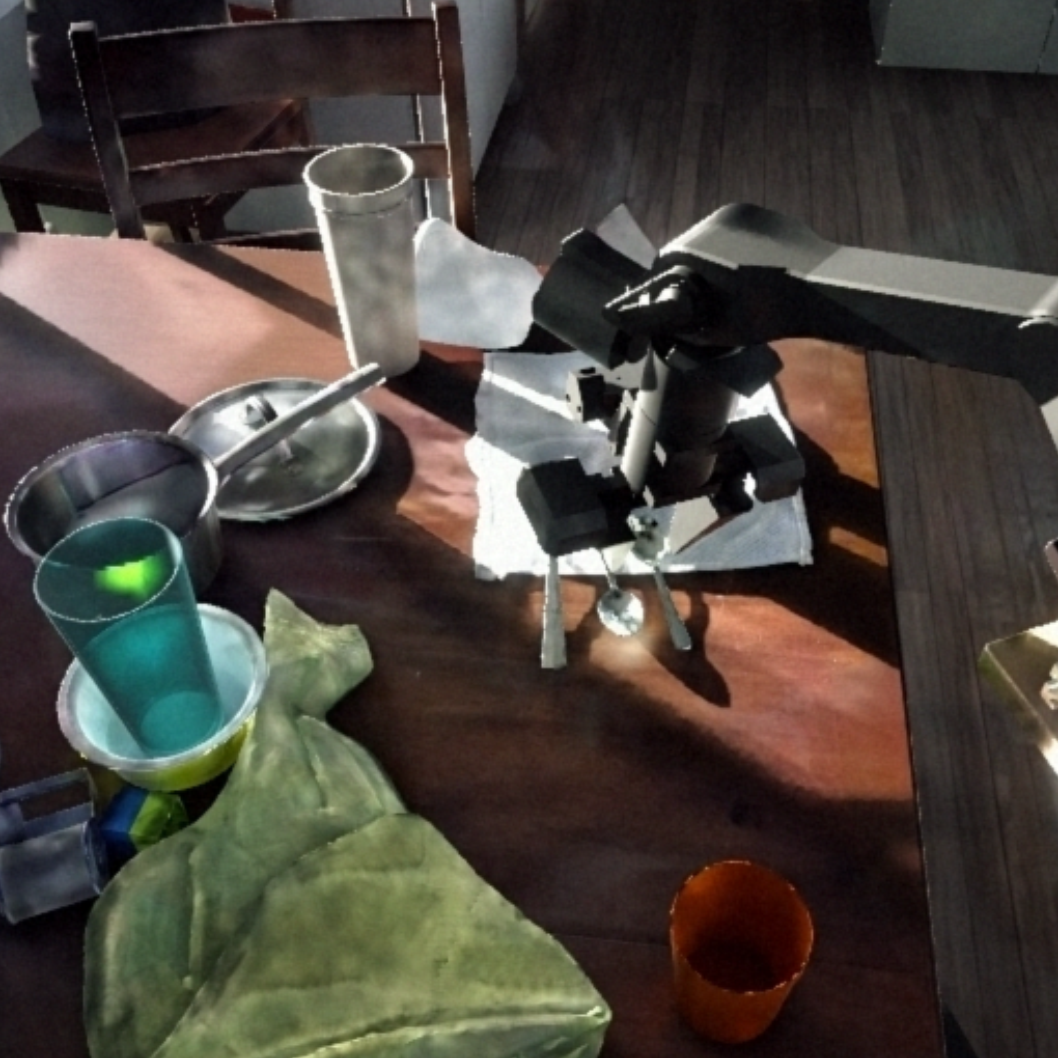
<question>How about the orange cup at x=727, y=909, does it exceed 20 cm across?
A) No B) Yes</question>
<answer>A) No</answer>
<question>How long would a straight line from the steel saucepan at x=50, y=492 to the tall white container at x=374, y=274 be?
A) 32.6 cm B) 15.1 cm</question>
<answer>A) 32.6 cm</answer>
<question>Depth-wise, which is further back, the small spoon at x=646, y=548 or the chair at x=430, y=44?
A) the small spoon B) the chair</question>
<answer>B) the chair</answer>
